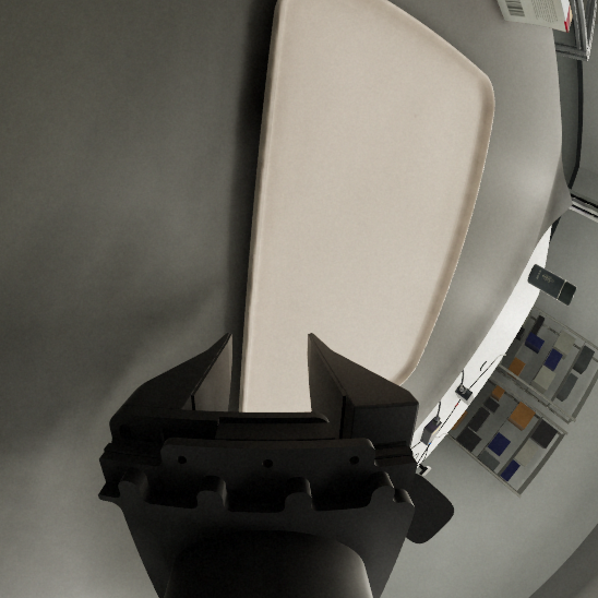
Can you tell how far the cookie box at (x=510, y=16) is from the camera?

22.5 centimetres.

Depth estimate for the spot at (x=272, y=251), please.

19.3 centimetres.

The spot at (x=447, y=255) nearer to the lens than the spot at (x=310, y=373)? Return a boolean.

False

How much distance separates the camera from the spot at (x=492, y=26)?

23.0 centimetres.

